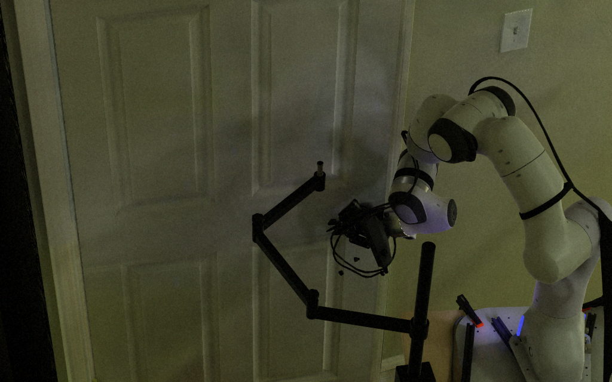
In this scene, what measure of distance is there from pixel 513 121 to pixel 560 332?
0.504 meters

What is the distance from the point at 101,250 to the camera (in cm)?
358.2

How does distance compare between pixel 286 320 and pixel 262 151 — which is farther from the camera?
pixel 286 320

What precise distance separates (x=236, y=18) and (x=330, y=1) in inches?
8.59

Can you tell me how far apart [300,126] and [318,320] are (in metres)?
0.721

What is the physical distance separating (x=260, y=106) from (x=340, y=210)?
43.1 cm

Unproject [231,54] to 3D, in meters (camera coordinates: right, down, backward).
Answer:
(-0.171, -0.313, -3.248)

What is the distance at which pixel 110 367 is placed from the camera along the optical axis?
388.9 cm

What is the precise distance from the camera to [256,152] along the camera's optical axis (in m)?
3.478

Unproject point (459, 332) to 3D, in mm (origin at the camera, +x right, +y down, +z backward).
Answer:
(361, 331, -3317)

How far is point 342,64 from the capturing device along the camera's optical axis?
131.82 inches

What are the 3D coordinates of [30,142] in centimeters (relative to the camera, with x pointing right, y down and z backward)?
(-63.9, -11.2, -328.4)

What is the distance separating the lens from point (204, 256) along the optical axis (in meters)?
3.687

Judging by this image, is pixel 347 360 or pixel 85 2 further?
pixel 347 360

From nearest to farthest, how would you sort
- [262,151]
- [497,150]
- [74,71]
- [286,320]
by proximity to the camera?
1. [497,150]
2. [74,71]
3. [262,151]
4. [286,320]

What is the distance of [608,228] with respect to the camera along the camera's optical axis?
299.7 cm

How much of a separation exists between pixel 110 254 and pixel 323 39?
80.9 cm

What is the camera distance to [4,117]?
3.350 metres

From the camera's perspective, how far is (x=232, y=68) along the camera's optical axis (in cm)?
327.7

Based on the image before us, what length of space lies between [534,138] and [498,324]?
0.533 m

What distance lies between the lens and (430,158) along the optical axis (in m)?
3.202

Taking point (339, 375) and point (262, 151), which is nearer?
point (262, 151)

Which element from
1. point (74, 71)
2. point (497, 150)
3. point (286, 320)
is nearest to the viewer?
point (497, 150)
